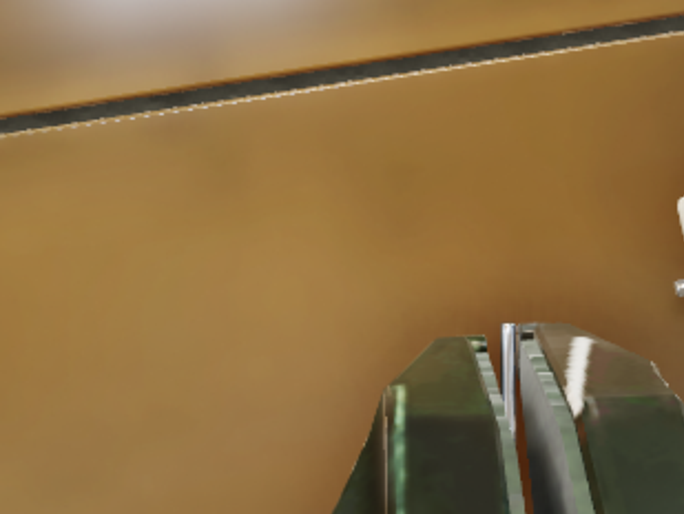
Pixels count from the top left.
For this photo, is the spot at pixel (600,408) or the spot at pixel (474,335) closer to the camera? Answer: spot at pixel (600,408)
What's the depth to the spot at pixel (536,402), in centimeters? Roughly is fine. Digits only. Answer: 9
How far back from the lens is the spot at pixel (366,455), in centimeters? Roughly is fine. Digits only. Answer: 8
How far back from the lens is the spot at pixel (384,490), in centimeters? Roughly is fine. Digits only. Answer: 8
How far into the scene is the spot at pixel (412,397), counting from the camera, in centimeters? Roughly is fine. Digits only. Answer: 8
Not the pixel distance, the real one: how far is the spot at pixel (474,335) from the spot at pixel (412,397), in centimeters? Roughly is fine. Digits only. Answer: 2
